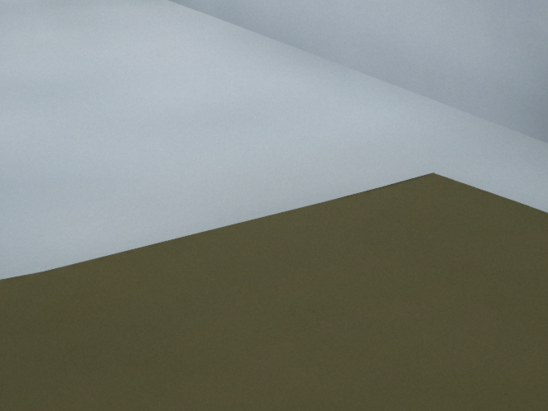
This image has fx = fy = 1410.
Query: the camera and point (318, 243) more than 45 inches apart?
Result: no
Query: what depth is point (138, 258) at
Round it.
Result: around 19 inches
Query: I want to know how far point (413, 186) is from the camera. Round it.
Result: around 20 inches
